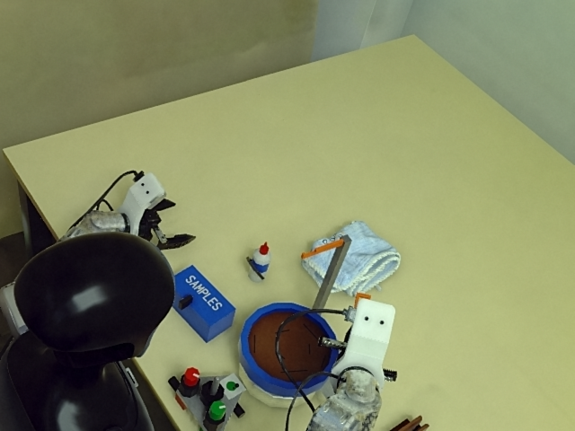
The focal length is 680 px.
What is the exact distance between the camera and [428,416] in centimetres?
115.1

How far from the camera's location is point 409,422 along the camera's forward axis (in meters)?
1.13

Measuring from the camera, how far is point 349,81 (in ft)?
5.79

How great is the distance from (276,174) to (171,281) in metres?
0.84

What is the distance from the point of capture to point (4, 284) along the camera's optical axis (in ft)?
6.66

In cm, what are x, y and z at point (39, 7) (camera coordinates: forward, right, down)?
(165.7, -60.0, -50.4)

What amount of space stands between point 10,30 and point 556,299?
1.40 metres

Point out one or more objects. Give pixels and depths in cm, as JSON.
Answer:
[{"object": "box", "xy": [216, 311], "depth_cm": 114.3}, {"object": "triangular plate assembly", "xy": [207, 420], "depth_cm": 100.0}, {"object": "bottle", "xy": [261, 263], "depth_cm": 122.5}, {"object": "metal stand", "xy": [319, 303], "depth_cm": 117.2}]

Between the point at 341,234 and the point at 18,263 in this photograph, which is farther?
the point at 18,263

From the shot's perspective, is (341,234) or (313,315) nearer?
(313,315)

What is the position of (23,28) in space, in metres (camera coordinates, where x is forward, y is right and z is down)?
(1.674, -0.646, -0.459)

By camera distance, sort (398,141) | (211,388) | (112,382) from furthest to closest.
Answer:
(398,141) → (211,388) → (112,382)

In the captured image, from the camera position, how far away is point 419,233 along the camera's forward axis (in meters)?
1.44

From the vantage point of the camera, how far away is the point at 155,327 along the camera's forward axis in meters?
0.65

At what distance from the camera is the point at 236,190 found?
55.77 inches

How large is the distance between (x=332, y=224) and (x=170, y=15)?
2.908ft

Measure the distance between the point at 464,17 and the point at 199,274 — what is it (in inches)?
61.30

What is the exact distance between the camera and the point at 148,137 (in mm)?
1470
